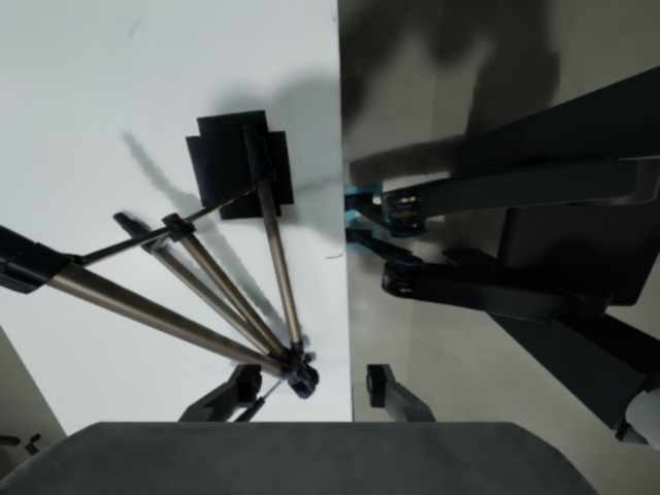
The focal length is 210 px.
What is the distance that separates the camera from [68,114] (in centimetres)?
31.7

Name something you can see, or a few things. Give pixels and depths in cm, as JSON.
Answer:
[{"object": "tripod", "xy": [46, 267], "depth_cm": 14.2}]

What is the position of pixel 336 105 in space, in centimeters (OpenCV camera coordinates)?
(0.9, -19.3, 28.1)

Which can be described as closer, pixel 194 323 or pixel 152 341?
pixel 194 323

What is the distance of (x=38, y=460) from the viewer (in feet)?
0.240

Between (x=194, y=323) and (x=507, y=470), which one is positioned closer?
(x=507, y=470)

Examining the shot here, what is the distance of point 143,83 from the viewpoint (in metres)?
0.294

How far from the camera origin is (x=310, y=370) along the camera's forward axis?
374 mm

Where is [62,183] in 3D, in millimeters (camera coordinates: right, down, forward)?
(-455, -109, 350)

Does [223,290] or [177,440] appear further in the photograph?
[223,290]

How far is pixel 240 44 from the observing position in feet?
0.888

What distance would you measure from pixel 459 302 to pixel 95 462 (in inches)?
25.25

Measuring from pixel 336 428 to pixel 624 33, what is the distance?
1.566m

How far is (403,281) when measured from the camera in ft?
1.839

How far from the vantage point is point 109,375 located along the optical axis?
0.479 metres

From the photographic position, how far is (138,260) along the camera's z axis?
1.249 ft

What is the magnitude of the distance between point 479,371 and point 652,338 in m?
1.033

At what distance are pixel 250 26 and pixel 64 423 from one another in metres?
1.005
